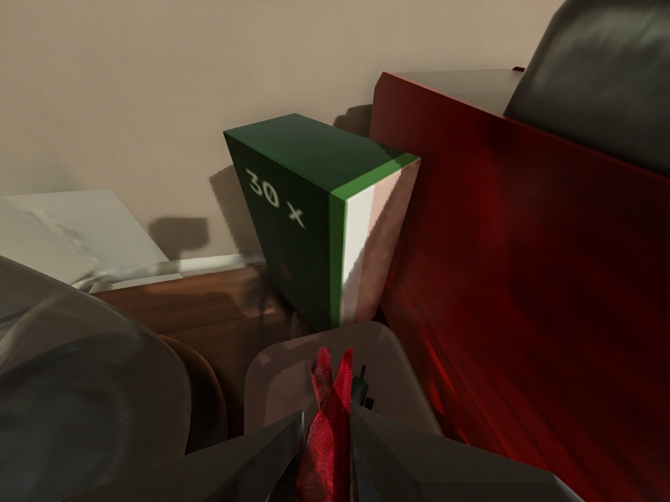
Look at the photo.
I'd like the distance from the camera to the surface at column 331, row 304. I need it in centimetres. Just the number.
14.5
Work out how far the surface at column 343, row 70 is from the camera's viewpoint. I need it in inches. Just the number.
6.4
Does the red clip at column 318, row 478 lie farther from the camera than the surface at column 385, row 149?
no
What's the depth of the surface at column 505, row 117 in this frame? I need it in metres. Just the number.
0.075
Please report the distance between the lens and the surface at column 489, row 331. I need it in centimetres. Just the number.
9.7
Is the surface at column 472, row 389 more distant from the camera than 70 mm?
yes
